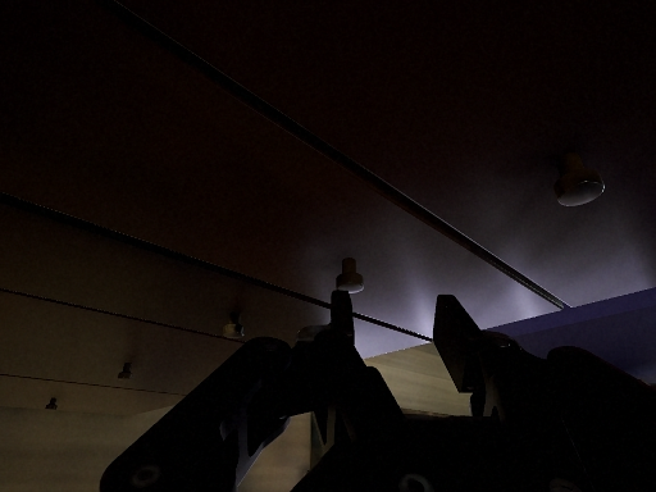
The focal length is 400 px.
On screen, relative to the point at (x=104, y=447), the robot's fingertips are higher.
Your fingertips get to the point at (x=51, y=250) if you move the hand 170 mm to the left, 13 mm up and 47 mm forward.
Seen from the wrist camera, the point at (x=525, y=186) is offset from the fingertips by 56 mm to the right.
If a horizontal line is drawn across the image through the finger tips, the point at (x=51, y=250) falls above it.
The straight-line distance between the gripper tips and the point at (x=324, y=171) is 65 mm.
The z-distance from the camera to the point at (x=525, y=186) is 167 mm.
